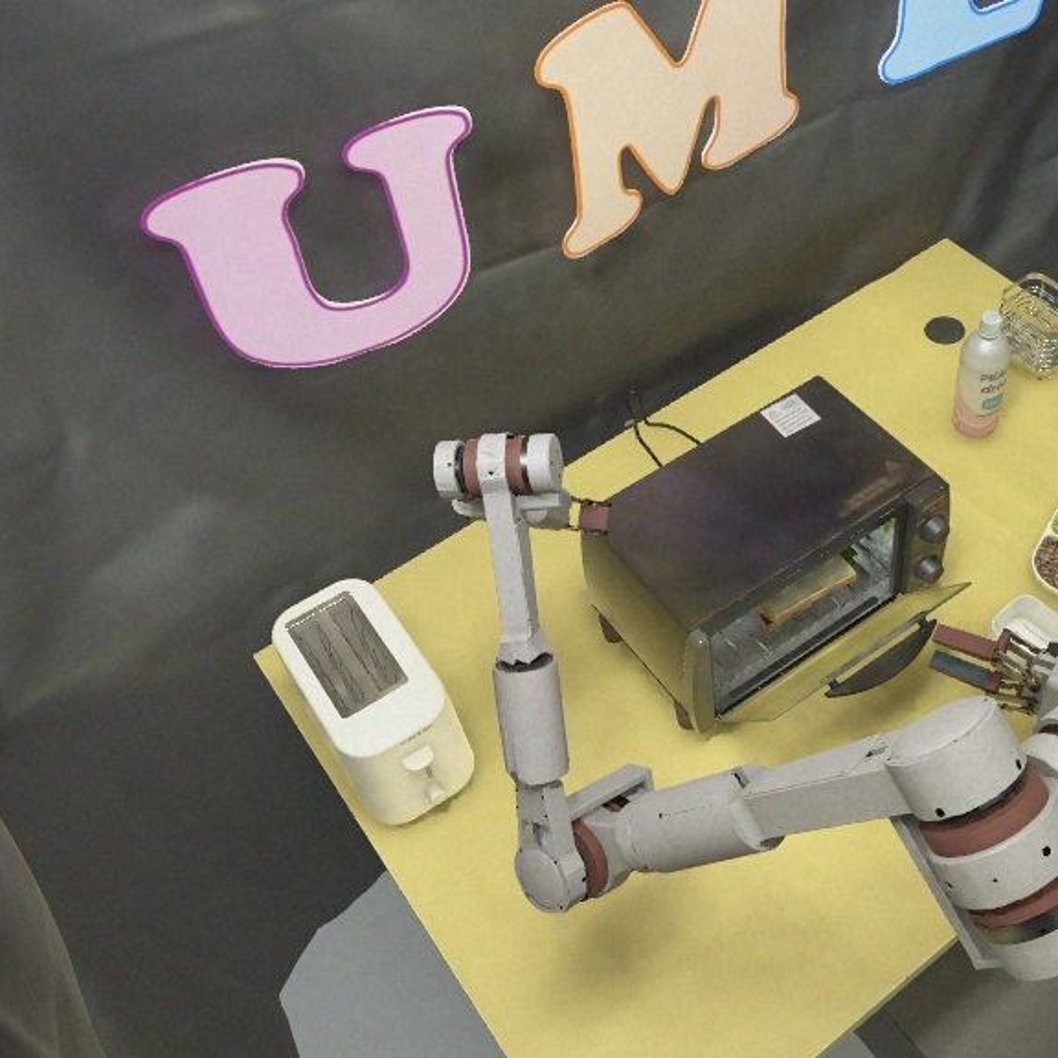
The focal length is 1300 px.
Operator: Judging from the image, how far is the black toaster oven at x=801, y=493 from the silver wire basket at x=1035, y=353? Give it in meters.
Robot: 0.59 m.
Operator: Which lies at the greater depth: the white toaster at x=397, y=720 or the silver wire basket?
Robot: The silver wire basket.
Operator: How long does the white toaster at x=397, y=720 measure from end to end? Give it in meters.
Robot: 0.27 m.
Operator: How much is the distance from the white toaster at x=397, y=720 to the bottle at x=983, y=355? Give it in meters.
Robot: 0.86 m.
